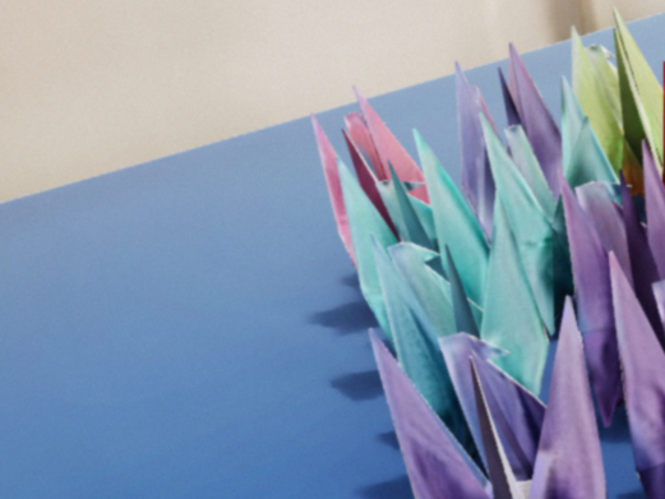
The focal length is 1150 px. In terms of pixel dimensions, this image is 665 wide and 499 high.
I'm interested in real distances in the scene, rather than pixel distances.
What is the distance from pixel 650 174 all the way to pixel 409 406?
92 mm

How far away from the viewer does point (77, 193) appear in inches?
22.92

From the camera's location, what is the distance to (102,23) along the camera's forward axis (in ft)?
2.176

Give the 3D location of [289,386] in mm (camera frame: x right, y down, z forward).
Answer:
(-13, 42, 353)

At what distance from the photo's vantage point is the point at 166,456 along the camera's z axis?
336 millimetres

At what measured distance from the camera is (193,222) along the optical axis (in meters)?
0.502

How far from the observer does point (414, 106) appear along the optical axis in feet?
1.850

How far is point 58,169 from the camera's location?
694mm

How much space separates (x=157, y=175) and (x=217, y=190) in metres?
0.055

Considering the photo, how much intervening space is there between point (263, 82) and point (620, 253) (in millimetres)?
424

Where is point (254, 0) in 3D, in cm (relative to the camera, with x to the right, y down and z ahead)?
(-4.3, -14.0, 66.4)

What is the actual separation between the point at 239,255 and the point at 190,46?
0.250 metres

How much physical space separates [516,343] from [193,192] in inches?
11.53

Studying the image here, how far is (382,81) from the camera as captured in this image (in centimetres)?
68.7

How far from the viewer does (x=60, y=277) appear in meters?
0.486

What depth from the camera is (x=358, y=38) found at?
0.676 m

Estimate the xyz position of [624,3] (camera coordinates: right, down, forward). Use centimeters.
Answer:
(15.7, -13.2, 61.9)
